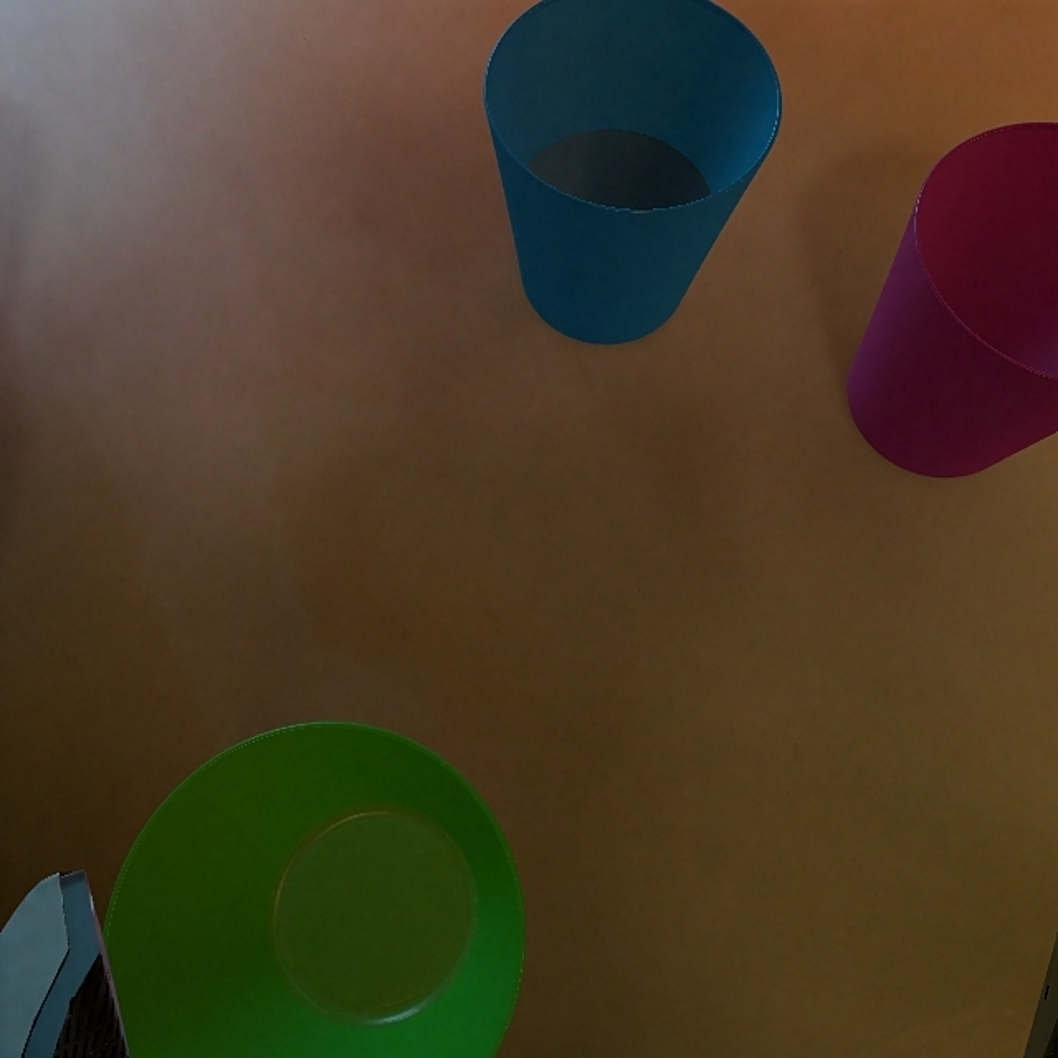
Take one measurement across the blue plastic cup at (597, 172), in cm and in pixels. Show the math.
True size ≈ 6.7 cm
Edges: (499, 172), (756, 172)
Size in the image = 756 − 499 = 257 px
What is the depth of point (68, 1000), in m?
0.08
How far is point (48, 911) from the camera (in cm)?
9.3
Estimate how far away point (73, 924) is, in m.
0.09
